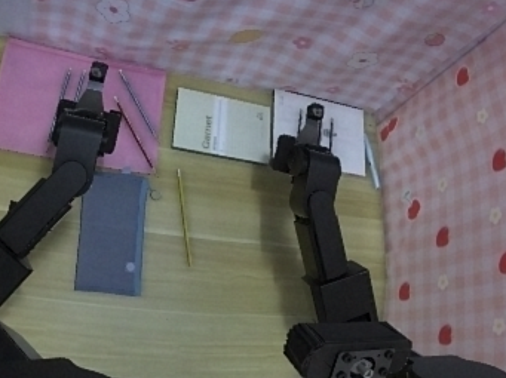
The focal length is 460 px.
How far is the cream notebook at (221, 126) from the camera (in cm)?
98.6
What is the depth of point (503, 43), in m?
0.773
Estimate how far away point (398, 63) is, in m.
0.930
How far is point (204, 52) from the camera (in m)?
0.914
